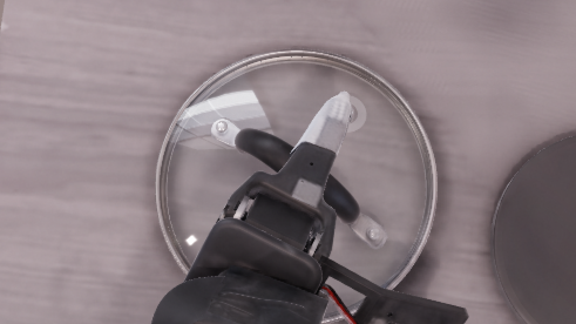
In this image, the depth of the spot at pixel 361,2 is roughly 30.7 inches.
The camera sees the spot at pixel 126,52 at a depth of 30.5 inches.
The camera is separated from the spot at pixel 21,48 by 30.5 inches.
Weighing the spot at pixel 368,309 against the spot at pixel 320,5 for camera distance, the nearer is the spot at pixel 368,309.
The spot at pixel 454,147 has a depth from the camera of 30.1 inches.
